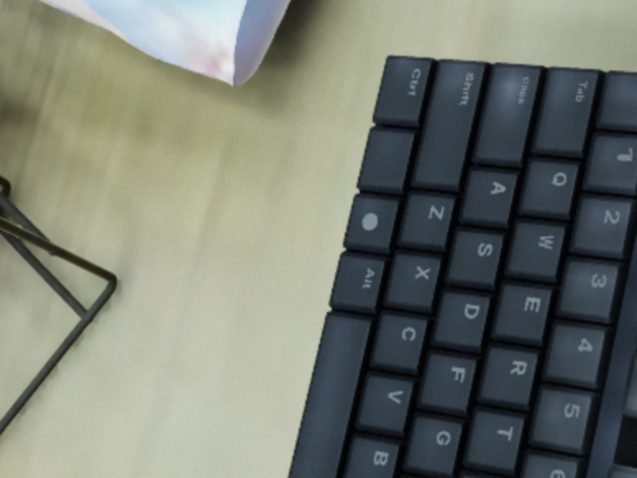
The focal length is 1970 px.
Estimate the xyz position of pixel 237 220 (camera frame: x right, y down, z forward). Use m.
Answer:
(-0.029, -0.007, 0.711)

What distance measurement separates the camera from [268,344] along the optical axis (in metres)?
0.692

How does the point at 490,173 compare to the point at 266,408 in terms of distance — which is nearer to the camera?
the point at 490,173

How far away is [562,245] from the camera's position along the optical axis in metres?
0.572

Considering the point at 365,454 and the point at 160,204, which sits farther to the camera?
the point at 160,204

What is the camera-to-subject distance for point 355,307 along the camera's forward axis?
0.602m

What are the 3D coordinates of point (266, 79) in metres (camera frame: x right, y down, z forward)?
(-0.019, -0.058, 0.720)

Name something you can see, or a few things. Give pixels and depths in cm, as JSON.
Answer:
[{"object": "black keyboard", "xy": [560, 247], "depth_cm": 57.2}]

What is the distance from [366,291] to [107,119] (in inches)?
7.32

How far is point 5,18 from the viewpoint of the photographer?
78.3 centimetres

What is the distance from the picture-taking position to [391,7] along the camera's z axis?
70.4 cm

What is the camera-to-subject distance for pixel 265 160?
71.2cm

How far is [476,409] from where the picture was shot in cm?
57.2

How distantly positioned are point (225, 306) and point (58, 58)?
0.434ft

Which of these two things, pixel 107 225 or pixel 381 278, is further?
pixel 107 225

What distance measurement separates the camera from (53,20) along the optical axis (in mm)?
772

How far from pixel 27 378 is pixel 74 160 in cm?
8.5

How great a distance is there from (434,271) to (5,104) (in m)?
0.248
